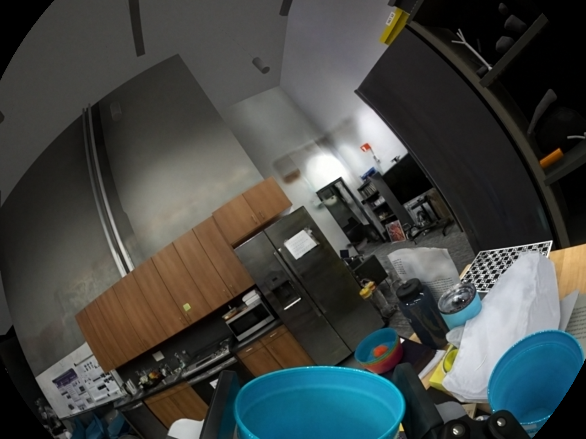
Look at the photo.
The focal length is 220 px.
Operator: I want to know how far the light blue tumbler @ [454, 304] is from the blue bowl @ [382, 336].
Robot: Around 257 millimeters, point to point.
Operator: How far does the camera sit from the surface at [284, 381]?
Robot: About 102 millimeters.
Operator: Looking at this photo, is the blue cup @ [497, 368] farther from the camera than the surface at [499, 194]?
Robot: no
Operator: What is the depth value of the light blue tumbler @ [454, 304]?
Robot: Estimated at 333 millimeters.
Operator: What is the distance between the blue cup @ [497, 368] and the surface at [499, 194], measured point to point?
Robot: I'd say 860 millimeters.
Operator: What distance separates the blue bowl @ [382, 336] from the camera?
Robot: Looks like 524 millimeters.
